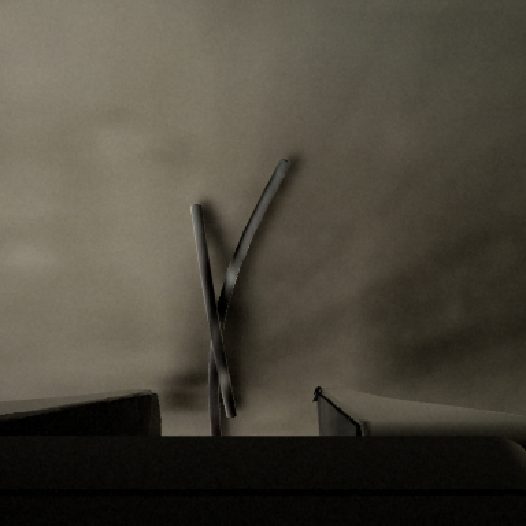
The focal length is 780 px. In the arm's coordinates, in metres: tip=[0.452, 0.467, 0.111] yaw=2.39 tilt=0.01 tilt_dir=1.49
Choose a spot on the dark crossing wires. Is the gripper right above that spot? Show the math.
Dark crossing wires: at (217, 334)
Going straight down, the gripper lands at: (246, 396)
Gap right in the image: about -0.005 m
Gap up in the image: about 0.014 m
Image right, in the arm's axes = (cos(yaw), sin(yaw)) = (cos(2.39), sin(2.39)) = (-0.731, 0.683)
Image up, in the arm's axes = (-sin(yaw), cos(yaw)) = (-0.683, -0.731)
Move = gap right * image right + gap up * image up = -0.005 * (-0.731, 0.683) + 0.014 * (-0.683, -0.731) = (-0.006, -0.014) m
Target = tip + move = (0.452, 0.467) + (-0.006, -0.014) = (0.446, 0.453) m
Length of the move = sqrt((-0.006)^2 + (-0.014)^2) = 0.015 m
Lined up (within 0.02 m)? 0.015 < 0.02, so yes
